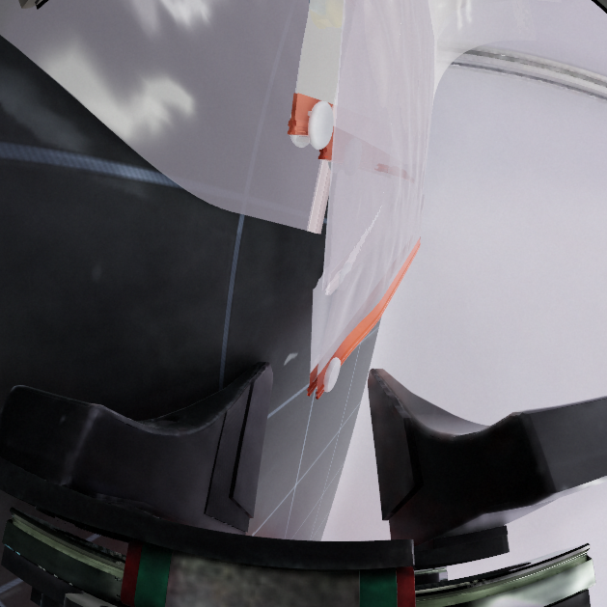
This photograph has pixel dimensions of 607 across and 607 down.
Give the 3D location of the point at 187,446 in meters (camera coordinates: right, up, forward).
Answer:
(-0.025, -0.030, 0.064)

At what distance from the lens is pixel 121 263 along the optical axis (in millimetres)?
72

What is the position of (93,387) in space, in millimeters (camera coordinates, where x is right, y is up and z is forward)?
(-53, -21, 71)

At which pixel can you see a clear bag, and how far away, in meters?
(369, 127), 0.115 meters

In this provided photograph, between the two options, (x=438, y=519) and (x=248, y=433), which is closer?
(x=438, y=519)

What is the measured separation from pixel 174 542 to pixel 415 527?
0.244 feet

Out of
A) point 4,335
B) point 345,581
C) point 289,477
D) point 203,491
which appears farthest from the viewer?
point 289,477

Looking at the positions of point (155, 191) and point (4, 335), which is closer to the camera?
point (4, 335)

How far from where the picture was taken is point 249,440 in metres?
0.109

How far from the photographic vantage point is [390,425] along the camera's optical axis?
0.328ft

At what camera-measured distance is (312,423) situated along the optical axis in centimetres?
24.7

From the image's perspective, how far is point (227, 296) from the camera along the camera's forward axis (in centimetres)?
11.5

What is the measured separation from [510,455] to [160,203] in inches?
3.52

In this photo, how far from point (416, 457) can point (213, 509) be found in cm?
5.4

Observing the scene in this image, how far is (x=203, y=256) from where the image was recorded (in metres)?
0.098

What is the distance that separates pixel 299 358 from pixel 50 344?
0.144 metres

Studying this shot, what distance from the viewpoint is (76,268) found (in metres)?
0.061

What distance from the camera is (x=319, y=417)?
26.2cm
